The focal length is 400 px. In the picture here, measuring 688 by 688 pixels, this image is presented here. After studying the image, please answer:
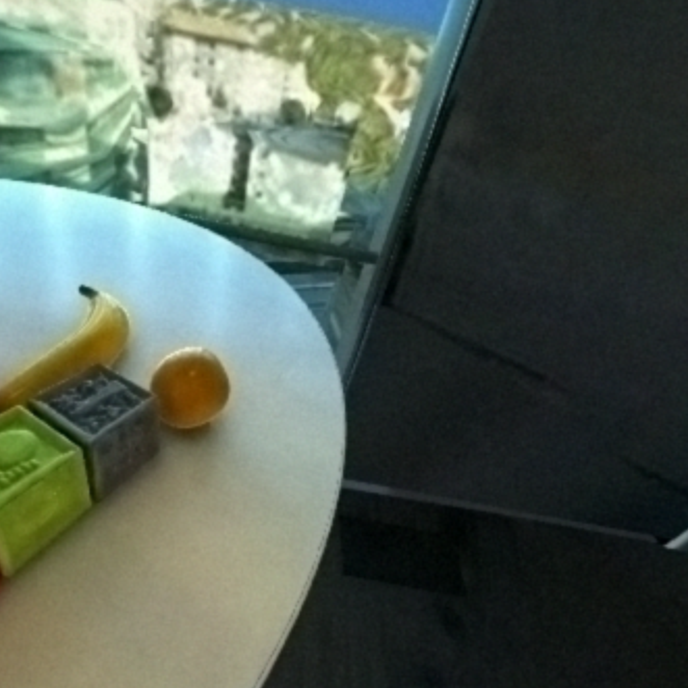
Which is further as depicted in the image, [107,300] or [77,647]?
[107,300]

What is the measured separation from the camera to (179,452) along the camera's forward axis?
26.3 cm

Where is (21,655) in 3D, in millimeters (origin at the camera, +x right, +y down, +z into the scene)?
(-151, 144, 141)

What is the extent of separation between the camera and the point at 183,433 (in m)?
0.278

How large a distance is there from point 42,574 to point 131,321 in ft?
0.853

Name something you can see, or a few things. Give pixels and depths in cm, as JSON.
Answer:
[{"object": "orange fruit", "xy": [183, 373], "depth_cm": 25.5}]

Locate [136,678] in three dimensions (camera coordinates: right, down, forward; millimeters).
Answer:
(-100, 155, 153)

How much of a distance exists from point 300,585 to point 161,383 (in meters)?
0.155

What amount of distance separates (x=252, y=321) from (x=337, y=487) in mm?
227

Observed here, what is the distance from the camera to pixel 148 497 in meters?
0.226

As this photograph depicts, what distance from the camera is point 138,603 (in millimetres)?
177

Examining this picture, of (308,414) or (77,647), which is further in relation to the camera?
(308,414)

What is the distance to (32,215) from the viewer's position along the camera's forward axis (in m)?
0.514

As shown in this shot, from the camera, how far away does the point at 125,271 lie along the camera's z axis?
0.455 meters

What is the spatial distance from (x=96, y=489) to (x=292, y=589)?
0.128m

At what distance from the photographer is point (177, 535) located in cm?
21.4

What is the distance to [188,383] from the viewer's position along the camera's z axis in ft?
0.832
